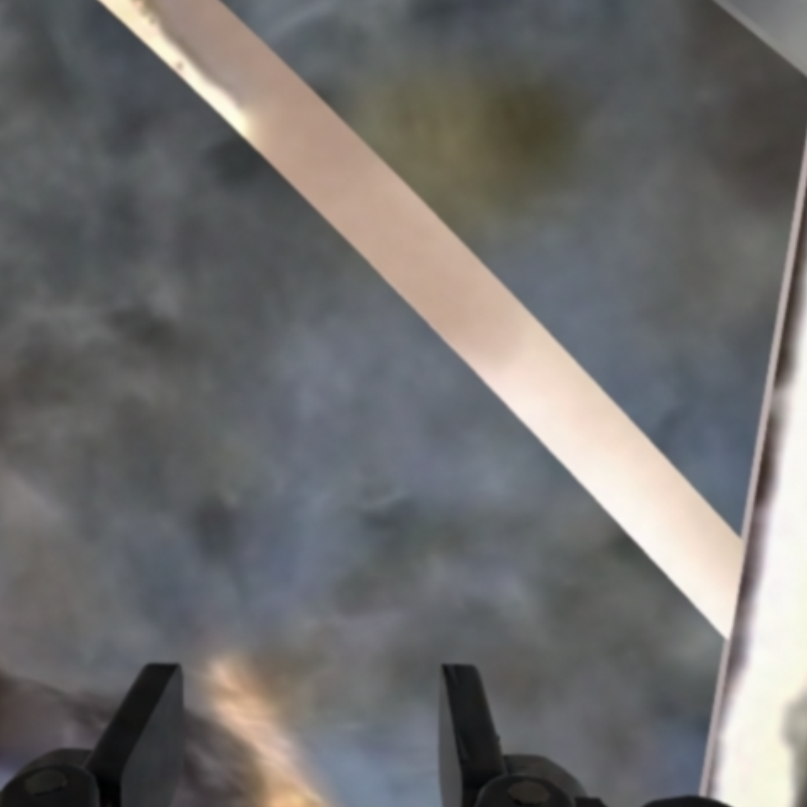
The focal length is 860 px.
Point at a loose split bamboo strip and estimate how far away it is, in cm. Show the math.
Location: (585, 429)
Opposite edges: (348, 242), (406, 184)
Size in pixels = sqrt((406 - 348)^2 + (242 - 184)^2) = 82 px
Real size ≈ 2.2 cm
Distance = focal length * real size / size in pixels = 860 * 2.2 / 82 = 23.1 cm
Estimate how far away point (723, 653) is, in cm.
25.1
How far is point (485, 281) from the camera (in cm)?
23.9
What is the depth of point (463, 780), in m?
0.117
